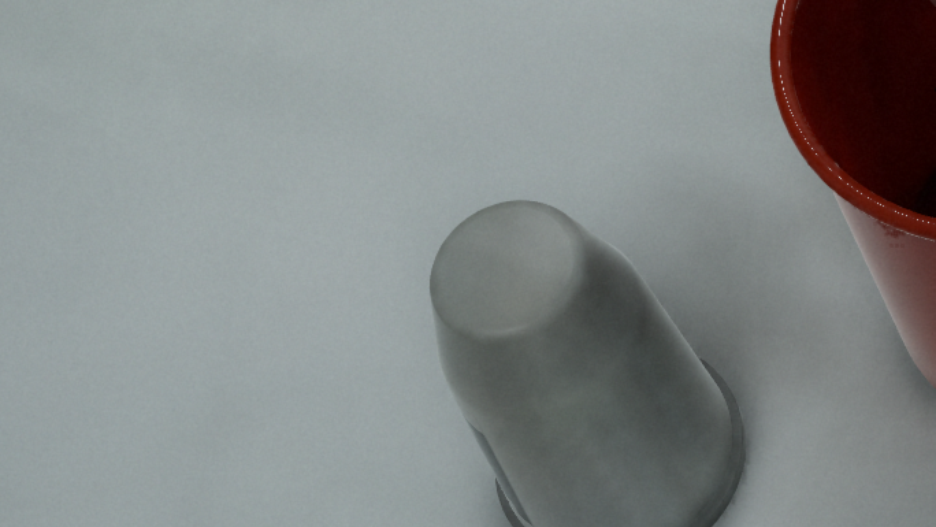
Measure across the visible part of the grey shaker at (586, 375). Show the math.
Actual span ~ 4.1 cm
Endpoints: (484, 456), (666, 313)
Span in the image = sqrt((666 - 484)**2 + (456 - 313)**2) = 231 px
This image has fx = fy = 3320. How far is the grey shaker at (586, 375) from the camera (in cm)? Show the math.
Depth = focal length * actual span / span in the image = 3320 * 4.1 / 231 = 58.9 cm
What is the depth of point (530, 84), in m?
0.658
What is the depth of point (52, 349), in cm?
66.4
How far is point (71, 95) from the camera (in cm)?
69.7
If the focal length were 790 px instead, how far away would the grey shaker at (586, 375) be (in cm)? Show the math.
Depth = focal length * actual span / span in the image = 790 * 4.1 / 231 = 14.0 cm
